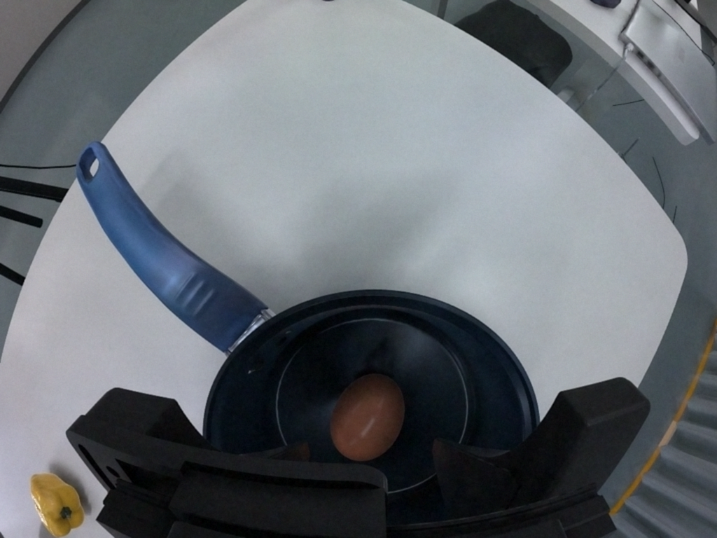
The brown egg @ x=356, y=434 lies at roughly 16 cm from the camera.
The distance of the silver laptop @ x=625, y=38 from the brown egg @ x=356, y=434 is about 57 cm.
The camera is separated from the silver laptop @ x=625, y=38 by 24 cm.
Of the spot at pixel x=414, y=67 and the spot at pixel x=547, y=36, the one nearer the lens is the spot at pixel x=414, y=67.
Seen from the camera, the spot at pixel x=514, y=39 lies at a depth of 59 cm.
